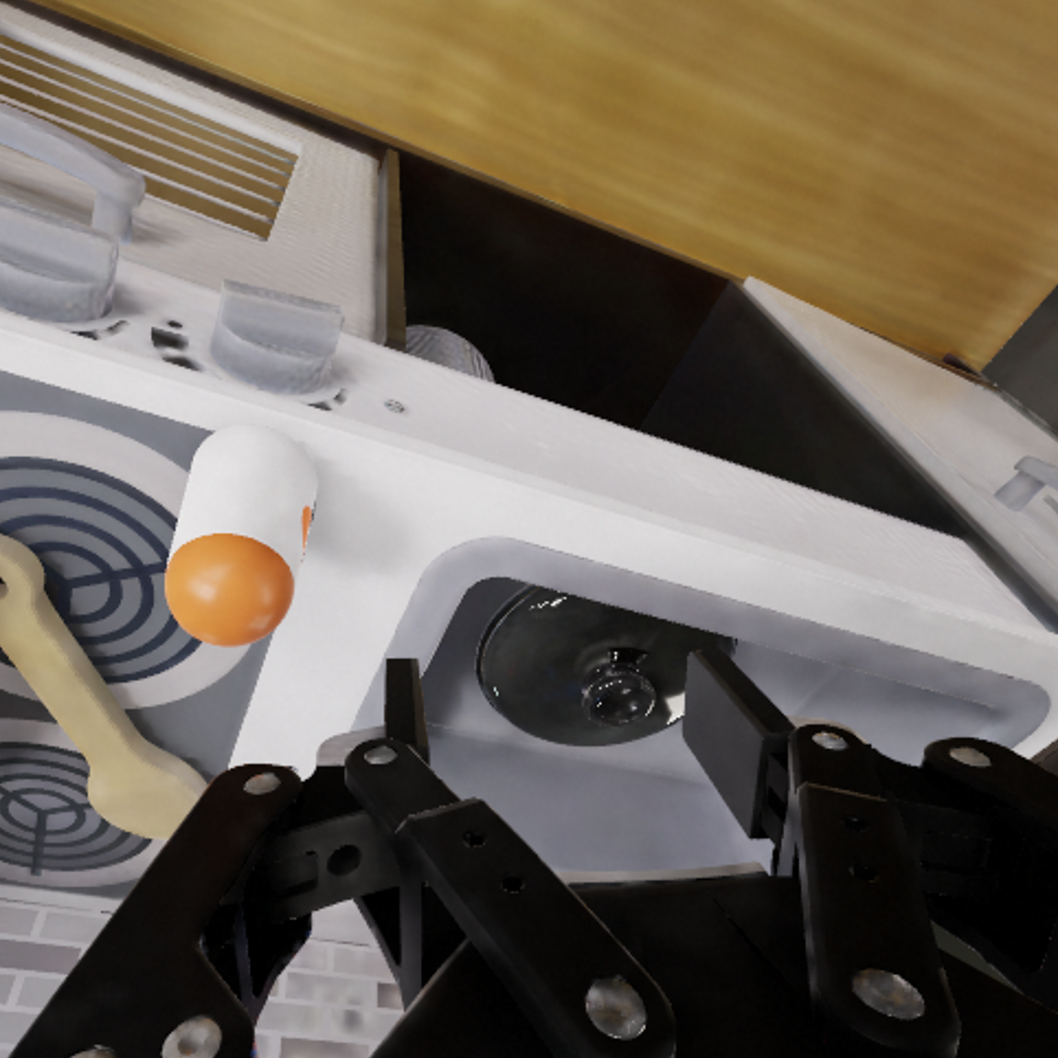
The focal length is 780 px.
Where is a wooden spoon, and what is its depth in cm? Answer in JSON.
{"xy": [128, 775], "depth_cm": 28.3}
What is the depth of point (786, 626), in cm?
26.0
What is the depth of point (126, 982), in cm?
8.1
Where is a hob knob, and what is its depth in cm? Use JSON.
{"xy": [66, 257], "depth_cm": 22.7}
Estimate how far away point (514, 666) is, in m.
0.346
